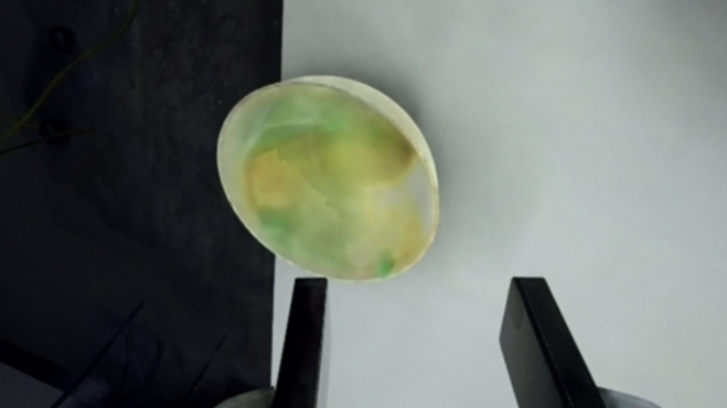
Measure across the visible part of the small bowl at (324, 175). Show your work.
Real size ≈ 8.0 cm
Edge pixels: (220, 179), (436, 179)
Size in the image = 436 − 220 = 216 px
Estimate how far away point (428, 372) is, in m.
0.254
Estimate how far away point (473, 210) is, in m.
0.190
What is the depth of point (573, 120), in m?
0.158
